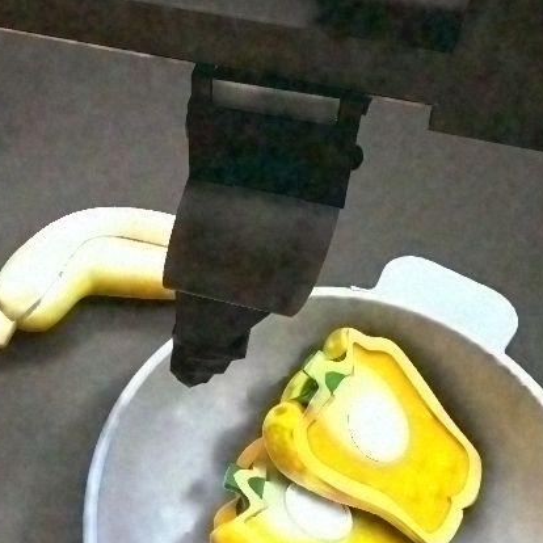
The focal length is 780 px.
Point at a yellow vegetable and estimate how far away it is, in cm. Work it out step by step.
Position in the image: (370, 447)
Edges: (291, 379), (477, 494)
Size in the image = sqrt((477 - 291)^2 + (494 - 379)^2) = 219 px
Physical size ≈ 5.9 cm
Distance from the camera = focal length * physical size / size in the image = 780 * 5.9 / 219 = 21.0 cm
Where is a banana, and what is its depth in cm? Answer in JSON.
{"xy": [92, 259], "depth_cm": 26.7}
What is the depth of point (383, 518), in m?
0.210
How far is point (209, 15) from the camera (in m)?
0.079
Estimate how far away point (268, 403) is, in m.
0.245
